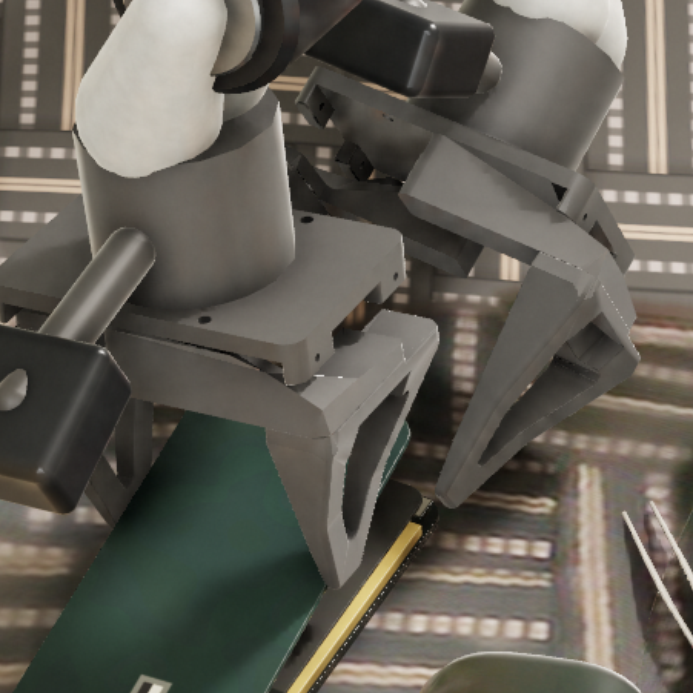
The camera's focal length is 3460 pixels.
What's the depth of the yellow-edged slab at pixel 343,623 in this frame, in millimeters?
Answer: 1017
What's the depth of the dark green phone cover at pixel 212,609 in this frame, in millimeters?
Answer: 999
What's the depth of point 351,188 in this frame, in millimeters?
Answer: 1108
What's the depth of point 294,386 in this frame, in millimeters?
Answer: 935
What's the depth of point 541,59 in this frame, in millimeters?
Answer: 1057
What's the depth of point 593,612 in this frame, in millimeters?
Answer: 1036
